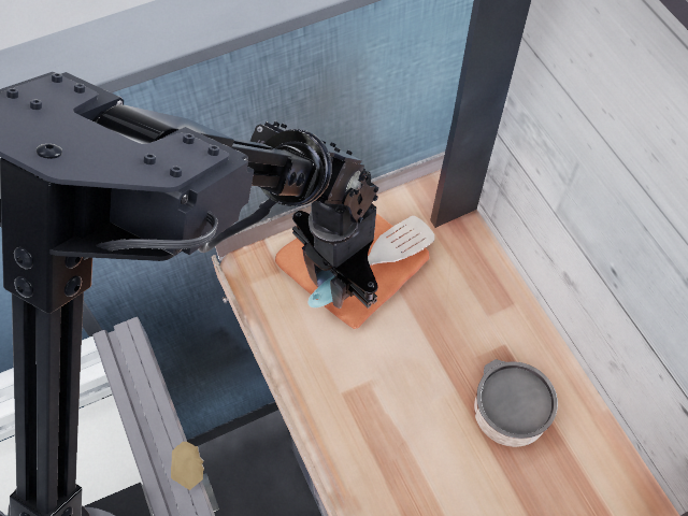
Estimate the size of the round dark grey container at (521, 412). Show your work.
True span ≈ 7.0 cm
Edge pixels: (507, 445), (525, 363)
Span in pixels = √((525 - 507)² + (445 - 363)²) = 84 px
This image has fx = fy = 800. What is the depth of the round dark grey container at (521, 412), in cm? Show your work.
Depth = focal length · true span / span in pixels = 800 · 7.0 / 84 = 66.7 cm
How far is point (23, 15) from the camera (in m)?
1.676
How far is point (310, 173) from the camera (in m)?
0.491
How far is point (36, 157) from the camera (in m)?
0.284
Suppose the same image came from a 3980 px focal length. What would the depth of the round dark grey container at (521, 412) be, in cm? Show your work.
Depth = focal length · true span / span in pixels = 3980 · 7.0 / 84 = 331.7 cm
